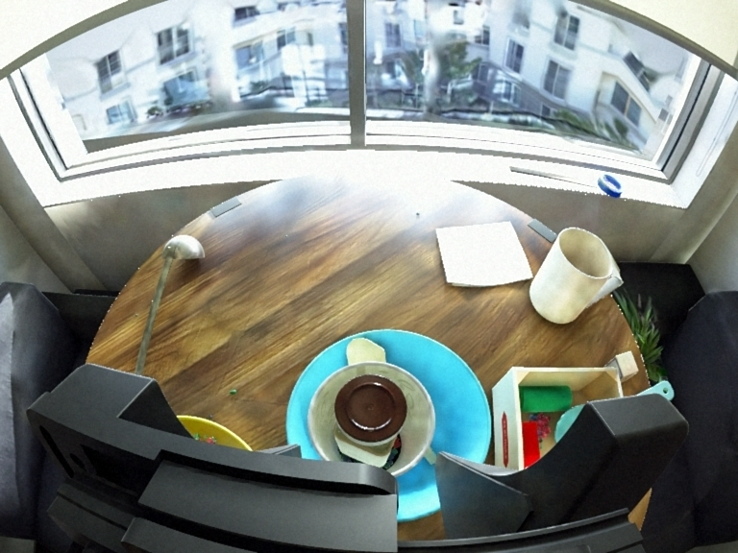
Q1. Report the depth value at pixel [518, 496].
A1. 6.1 cm

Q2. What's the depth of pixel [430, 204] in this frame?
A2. 54.3 cm

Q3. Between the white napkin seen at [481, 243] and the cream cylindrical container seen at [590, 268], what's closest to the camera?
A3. the cream cylindrical container

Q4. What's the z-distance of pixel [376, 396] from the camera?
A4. 20.2 cm

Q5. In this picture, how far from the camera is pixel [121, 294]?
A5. 42.7 cm

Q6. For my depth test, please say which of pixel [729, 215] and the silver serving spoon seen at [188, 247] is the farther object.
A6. pixel [729, 215]

